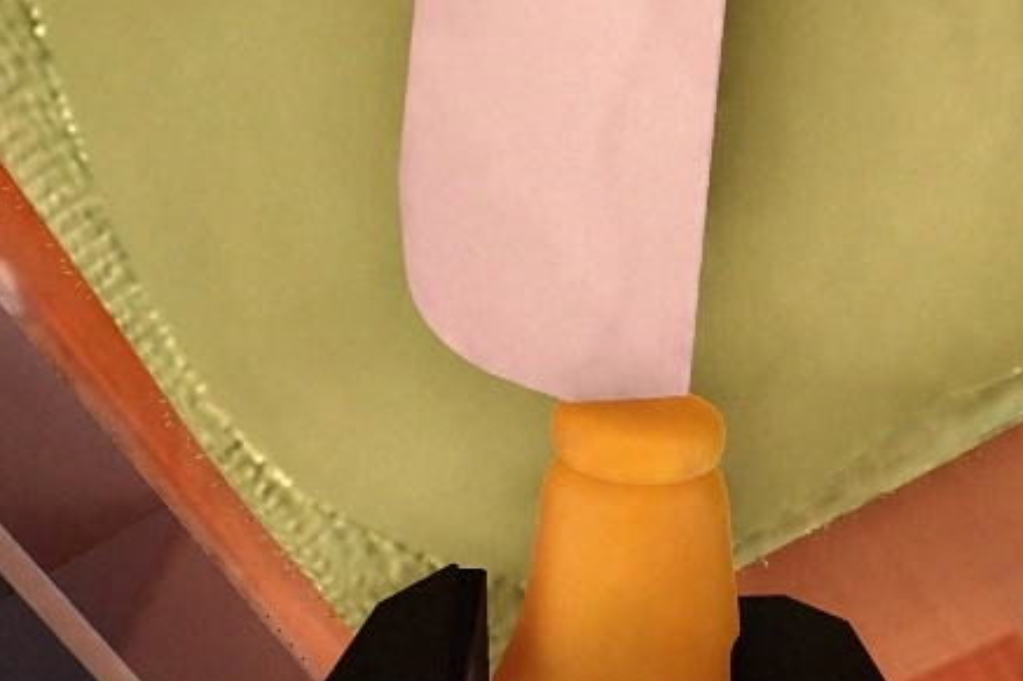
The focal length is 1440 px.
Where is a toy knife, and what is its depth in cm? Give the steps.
Pixel: (630, 574)
Endpoints: (398, 182), (706, 189)
Span in pixels = √((706 - 398)² + (189 - 182)²) = 308 px
Real span ≈ 2.6 cm
Distance from the camera = focal length × real span / span in pixels = 1440 × 2.6 / 308 = 12.2 cm
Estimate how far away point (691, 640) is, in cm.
12.6
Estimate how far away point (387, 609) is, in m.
0.130
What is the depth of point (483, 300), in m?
0.123
